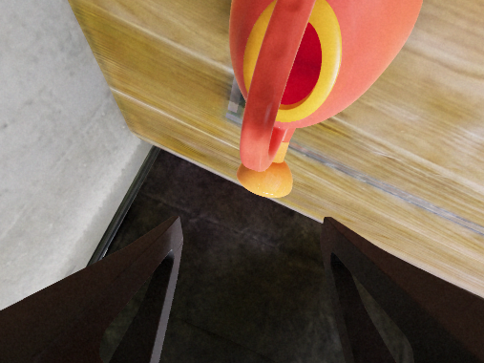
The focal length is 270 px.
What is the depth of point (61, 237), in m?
0.54
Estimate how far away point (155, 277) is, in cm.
10.0
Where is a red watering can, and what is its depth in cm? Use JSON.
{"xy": [339, 25], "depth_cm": 13.3}
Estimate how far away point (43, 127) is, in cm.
36.8
